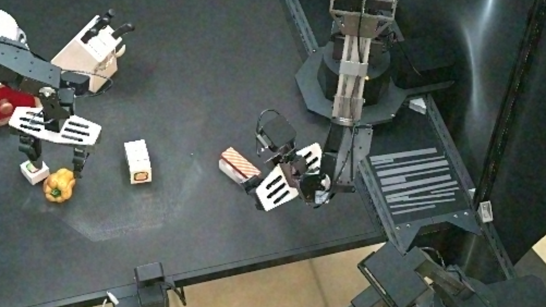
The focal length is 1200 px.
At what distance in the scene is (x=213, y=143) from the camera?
2.20 metres

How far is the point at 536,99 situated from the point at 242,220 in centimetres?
56.1

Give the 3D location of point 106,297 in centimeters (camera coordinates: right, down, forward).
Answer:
(-27.8, 24.1, 199.9)

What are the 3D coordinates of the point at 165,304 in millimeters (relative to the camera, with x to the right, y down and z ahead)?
(-179, 250, 1990)

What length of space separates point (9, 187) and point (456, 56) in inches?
35.10

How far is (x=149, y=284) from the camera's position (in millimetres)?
1995

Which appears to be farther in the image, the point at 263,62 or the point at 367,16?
the point at 263,62

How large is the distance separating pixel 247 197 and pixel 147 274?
0.26 metres

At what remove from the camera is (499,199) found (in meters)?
2.06

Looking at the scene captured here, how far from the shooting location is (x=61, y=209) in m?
2.10

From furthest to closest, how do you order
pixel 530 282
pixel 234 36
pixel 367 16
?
pixel 234 36, pixel 530 282, pixel 367 16

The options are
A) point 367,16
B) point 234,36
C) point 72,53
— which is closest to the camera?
point 367,16

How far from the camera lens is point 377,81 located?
2.19 metres

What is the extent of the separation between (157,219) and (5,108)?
1.132 feet

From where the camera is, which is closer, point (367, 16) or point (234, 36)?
point (367, 16)

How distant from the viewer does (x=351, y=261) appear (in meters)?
2.96

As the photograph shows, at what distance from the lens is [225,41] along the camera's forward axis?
7.728 feet

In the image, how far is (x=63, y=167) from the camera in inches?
84.72

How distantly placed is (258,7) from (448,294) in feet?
2.64

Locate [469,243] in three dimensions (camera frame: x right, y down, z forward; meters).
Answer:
(0.388, 0.178, 2.386)

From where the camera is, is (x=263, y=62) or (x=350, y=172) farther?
(x=263, y=62)

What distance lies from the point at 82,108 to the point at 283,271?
87.7 centimetres

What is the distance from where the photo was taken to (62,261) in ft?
6.66
